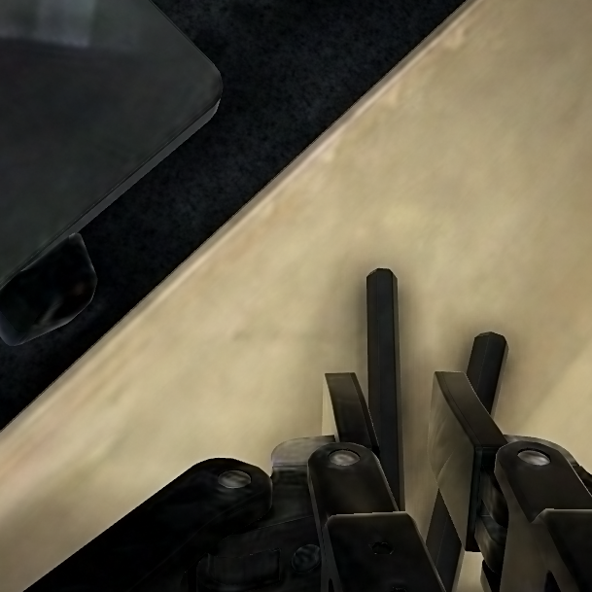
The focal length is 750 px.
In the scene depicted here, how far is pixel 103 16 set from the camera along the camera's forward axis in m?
0.355

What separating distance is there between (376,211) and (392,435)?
0.073 meters

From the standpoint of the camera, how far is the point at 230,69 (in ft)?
3.940

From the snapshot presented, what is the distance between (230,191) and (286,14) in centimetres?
33.3

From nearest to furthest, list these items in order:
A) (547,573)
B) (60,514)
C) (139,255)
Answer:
(547,573), (60,514), (139,255)

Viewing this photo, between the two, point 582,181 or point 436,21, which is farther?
point 436,21

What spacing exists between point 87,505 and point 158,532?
0.340ft

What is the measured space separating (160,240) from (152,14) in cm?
76.2

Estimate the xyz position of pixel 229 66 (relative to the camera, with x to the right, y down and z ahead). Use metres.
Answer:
(-0.106, -0.368, 1.202)

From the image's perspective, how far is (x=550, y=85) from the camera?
0.860 feet

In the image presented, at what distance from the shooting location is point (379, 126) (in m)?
0.242

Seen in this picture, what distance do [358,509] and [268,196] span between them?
5.36 inches

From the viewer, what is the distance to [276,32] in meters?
1.237

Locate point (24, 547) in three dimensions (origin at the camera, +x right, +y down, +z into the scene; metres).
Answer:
(-0.069, 0.064, 0.190)

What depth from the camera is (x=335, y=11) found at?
50.22 inches

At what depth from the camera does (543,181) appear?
25.3 cm

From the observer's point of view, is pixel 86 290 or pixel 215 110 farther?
pixel 215 110

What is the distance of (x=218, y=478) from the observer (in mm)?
116

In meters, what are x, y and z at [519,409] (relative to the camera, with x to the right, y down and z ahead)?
(0.069, 0.035, 0.233)

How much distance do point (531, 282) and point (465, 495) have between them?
12.2cm

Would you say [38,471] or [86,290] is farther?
[86,290]

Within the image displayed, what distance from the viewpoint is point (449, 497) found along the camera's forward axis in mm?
149

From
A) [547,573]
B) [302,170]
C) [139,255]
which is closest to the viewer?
[547,573]
